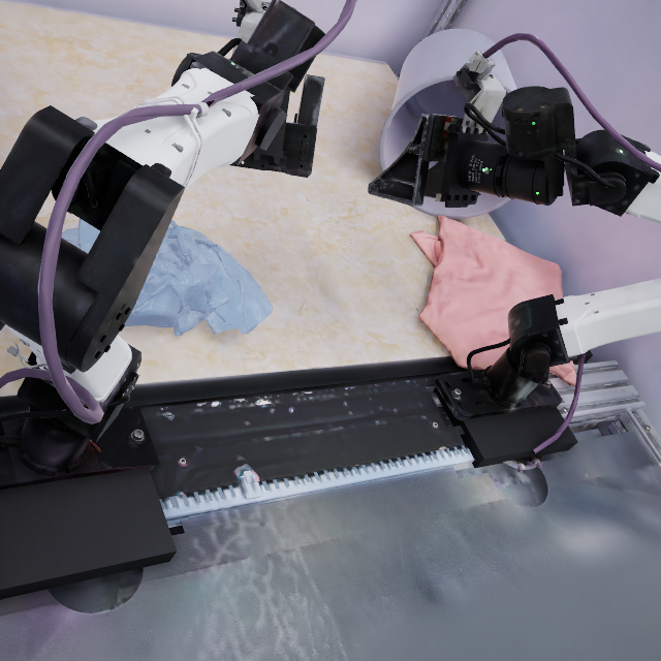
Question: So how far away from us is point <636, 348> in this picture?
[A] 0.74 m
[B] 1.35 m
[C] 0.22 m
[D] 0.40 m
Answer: B

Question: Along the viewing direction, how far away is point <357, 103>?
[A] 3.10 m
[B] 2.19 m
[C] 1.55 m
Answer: C

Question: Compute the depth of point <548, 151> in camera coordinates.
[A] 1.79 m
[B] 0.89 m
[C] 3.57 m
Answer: B

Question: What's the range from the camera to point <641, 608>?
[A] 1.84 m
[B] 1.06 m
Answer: B

